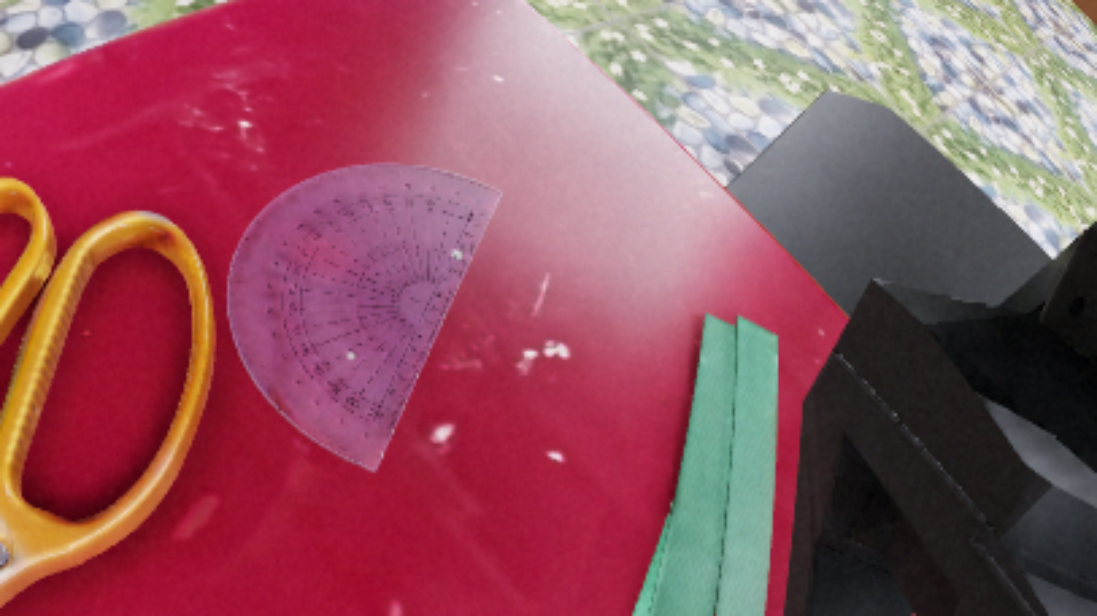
Tell me how wide the purple half round protractor @ [312, 268] is. Answer in inches. Roughly is fine. Leave out the unit.
Answer:
2
How distant is the green strip @ [752, 517] from the purple half round protractor @ [312, 268] (inches)? Roughly is fine. Leave out the unit.
Answer:
5
What's the depth to the purple half round protractor @ [312, 268] (inches)? Roughly is fine. Leave out the unit.
Answer:
9
What depth does the camera see the green strip @ [752, 517] at (inches)? Roughly is fine. Leave out the unit.
Answer:
8
